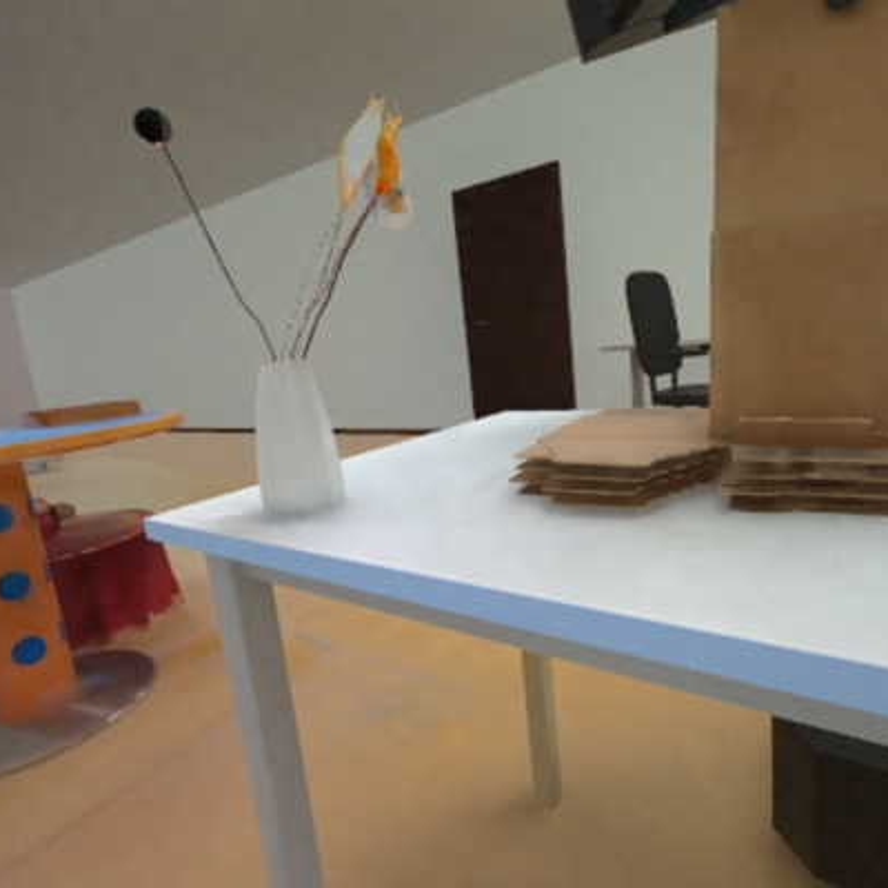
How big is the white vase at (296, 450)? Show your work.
True size ≈ 12.1 cm
Opposite edges: (283, 359), (305, 514)
Apparent size = √((305 − 283)² + (514 − 359)²) = 157 px
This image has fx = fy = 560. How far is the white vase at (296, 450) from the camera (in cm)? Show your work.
Depth = focal length × true size ÷ apparent size = 560 × 12.1 ÷ 157 = 43.2 cm
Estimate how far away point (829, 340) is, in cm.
39.0
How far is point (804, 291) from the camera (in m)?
0.391
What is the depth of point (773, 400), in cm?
41.3
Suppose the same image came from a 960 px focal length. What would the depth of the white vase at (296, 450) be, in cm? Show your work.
Depth = focal length × true size ÷ apparent size = 960 × 12.1 ÷ 157 = 74.0 cm
